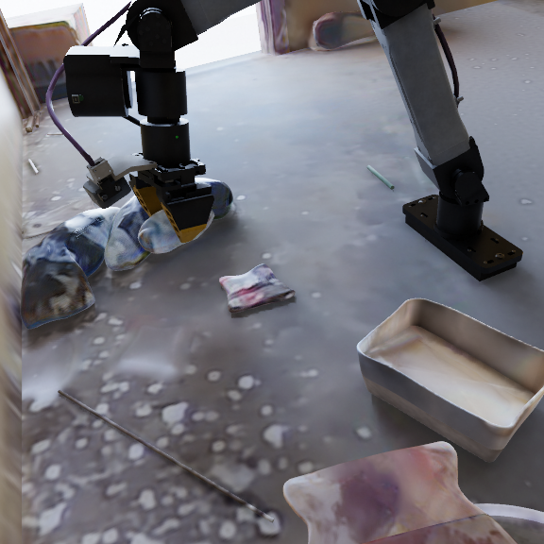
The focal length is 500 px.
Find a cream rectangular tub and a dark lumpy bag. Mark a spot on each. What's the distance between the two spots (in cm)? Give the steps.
Cream rectangular tub: at (483, 407), depth ≈ 50.3 cm
Dark lumpy bag: at (59, 263), depth ≈ 76.2 cm
Gap in the image plane ≈ 55.1 cm
Depth gap = 76.2 - 50.3 = 25.9 cm
Total distance = √(gap in the image plane² + depth gap²) = √(55.1² + 25.9²) = 60.9 cm
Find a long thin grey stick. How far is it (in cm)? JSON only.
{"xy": [211, 483], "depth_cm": 51.4}
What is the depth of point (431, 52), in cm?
57.5
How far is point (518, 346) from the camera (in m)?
0.52
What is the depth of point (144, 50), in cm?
51.0
